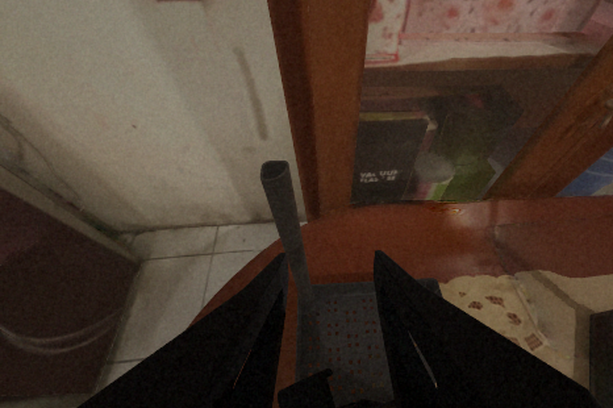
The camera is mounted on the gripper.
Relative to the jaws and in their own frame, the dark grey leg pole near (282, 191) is 2.4 centimeters to the left, 2.1 centimeters up and 3.0 centimeters forward.
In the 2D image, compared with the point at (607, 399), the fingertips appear higher.
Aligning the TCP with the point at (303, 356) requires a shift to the left.
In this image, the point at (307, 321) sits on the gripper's left.
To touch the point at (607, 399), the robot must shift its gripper 28.9 centimeters to the right, 23.6 centimeters down and 3.9 centimeters forward.
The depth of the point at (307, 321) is 29.3 centimeters.
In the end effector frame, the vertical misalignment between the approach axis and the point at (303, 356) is 20.1 centimeters down.
